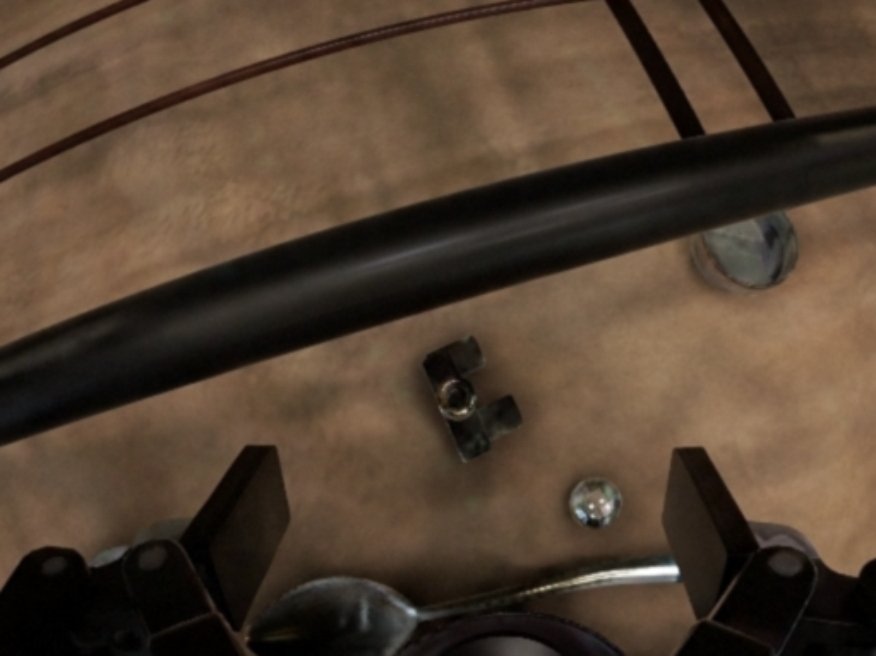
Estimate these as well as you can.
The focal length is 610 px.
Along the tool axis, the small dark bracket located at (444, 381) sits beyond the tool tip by 5 centimeters.
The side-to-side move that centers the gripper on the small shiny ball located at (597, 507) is 4 centimeters right.
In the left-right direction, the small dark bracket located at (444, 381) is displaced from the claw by 1 centimeter left.
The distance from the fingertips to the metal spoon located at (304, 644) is 11 centimeters.
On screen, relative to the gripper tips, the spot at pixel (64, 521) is lower.
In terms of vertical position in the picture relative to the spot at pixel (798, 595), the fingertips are further up.
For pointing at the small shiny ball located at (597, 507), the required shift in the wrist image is down.
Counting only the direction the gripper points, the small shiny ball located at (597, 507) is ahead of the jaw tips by 4 centimeters.
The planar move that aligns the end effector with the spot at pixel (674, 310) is 7 centimeters right and 1 centimeter up.
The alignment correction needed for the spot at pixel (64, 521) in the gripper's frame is 17 centimeters left and 6 centimeters down.
